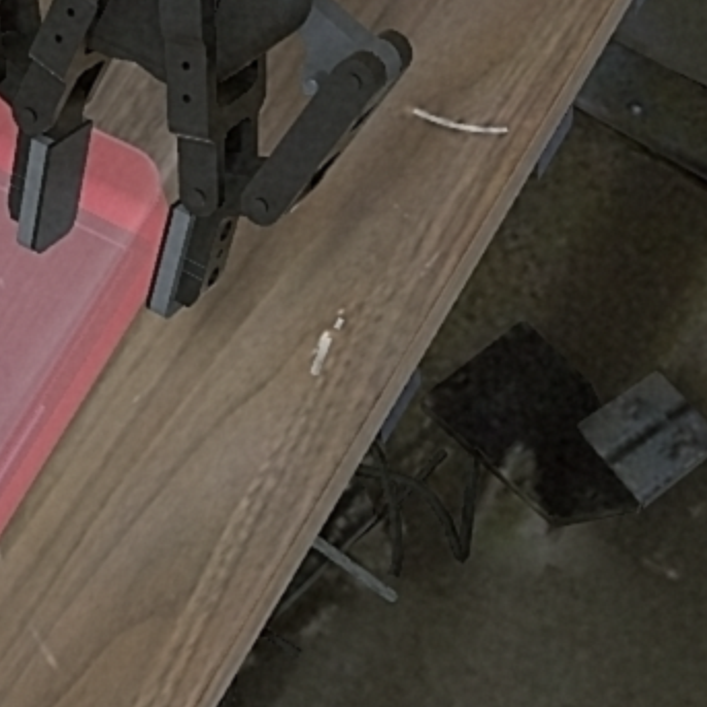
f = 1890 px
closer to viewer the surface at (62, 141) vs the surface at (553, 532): surface at (62, 141)
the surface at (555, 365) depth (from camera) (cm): 147.7
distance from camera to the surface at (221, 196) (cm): 50.6
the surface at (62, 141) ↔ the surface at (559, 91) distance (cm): 17.4
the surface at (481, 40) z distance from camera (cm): 62.1
